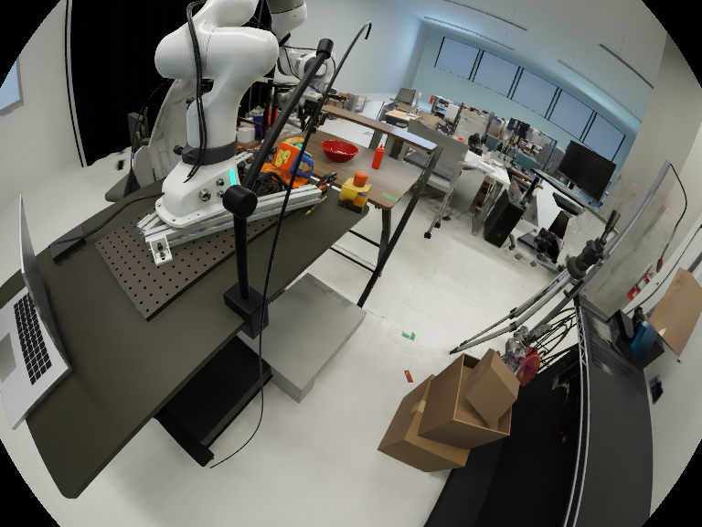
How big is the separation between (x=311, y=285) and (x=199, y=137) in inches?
33.77

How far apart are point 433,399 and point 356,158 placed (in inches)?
38.83

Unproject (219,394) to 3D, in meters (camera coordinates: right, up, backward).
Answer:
(-0.452, -0.452, -0.781)

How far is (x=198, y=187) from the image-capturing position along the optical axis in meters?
0.48

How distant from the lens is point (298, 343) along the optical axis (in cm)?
99.8

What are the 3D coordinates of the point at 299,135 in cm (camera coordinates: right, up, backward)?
(-24.9, 61.5, -118.9)

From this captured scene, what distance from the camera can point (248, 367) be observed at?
0.88 meters

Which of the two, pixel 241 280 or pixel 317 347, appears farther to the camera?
pixel 317 347

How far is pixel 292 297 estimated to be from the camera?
3.752 feet

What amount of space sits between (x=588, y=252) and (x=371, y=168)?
0.87 m

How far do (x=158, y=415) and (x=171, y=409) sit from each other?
0.355 ft

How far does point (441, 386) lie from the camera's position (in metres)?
0.78

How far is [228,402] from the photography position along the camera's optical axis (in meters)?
0.77

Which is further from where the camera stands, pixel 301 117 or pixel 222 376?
pixel 301 117

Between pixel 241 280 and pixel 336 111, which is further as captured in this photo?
pixel 336 111

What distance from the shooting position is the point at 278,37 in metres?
0.66

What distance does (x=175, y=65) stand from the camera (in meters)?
0.33
